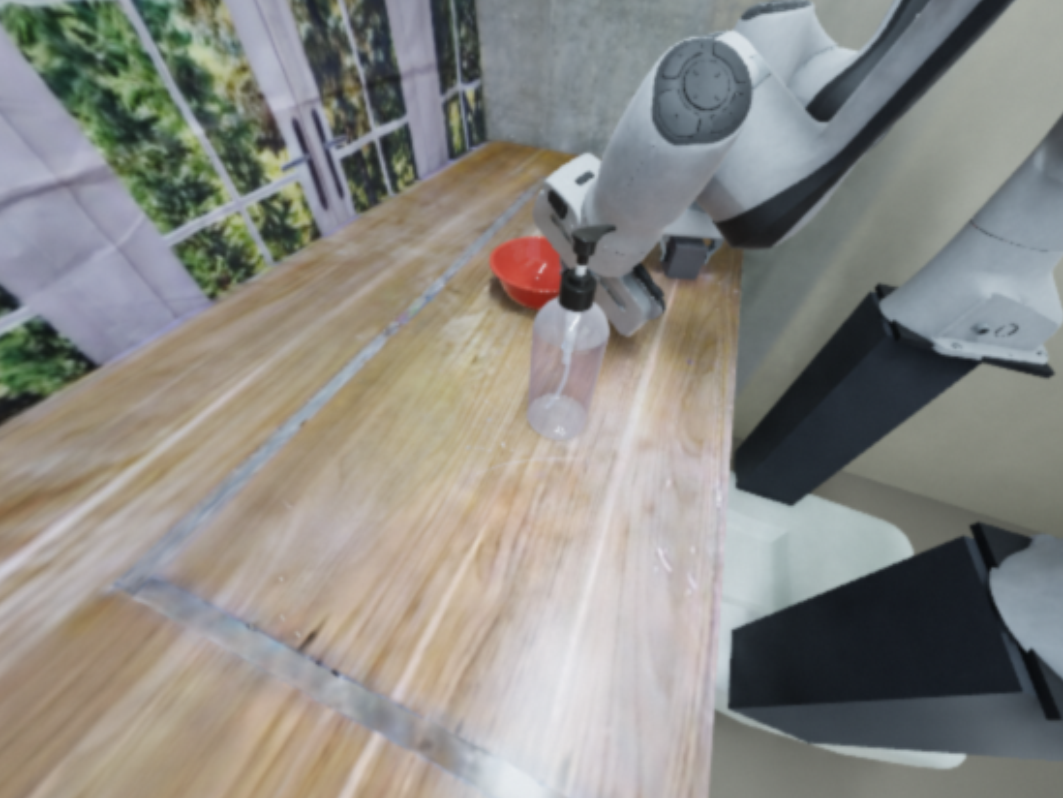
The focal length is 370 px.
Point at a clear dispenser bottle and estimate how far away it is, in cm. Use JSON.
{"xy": [577, 359], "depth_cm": 32.2}
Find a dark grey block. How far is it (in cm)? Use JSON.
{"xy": [696, 248], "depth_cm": 60.6}
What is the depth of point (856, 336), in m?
0.668
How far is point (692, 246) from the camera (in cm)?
60.8
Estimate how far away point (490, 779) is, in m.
0.242
